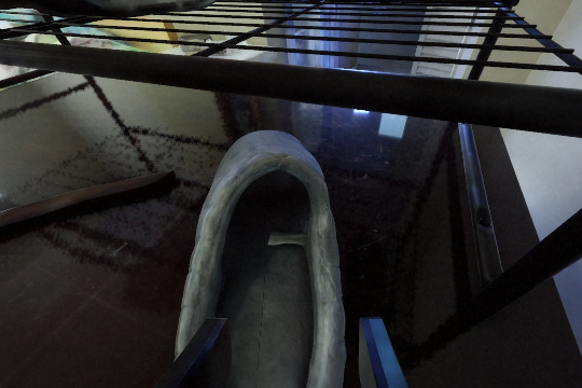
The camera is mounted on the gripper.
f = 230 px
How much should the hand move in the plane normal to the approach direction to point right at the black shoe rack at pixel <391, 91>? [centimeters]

Right: 3.3 cm, up: 8.5 cm

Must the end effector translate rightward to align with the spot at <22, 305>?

Nope

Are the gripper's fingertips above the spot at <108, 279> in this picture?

Nope

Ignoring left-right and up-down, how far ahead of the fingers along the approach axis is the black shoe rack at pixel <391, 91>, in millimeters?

~11 mm

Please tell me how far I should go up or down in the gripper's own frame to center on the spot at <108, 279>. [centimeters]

Down: 3.3 cm

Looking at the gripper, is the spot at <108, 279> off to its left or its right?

Left

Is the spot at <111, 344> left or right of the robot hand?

Left

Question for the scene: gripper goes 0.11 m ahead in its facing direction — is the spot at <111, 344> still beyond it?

Nope

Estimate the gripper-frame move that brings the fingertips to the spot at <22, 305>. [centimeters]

Left: 21.5 cm, down: 4.5 cm, forward: 8.8 cm

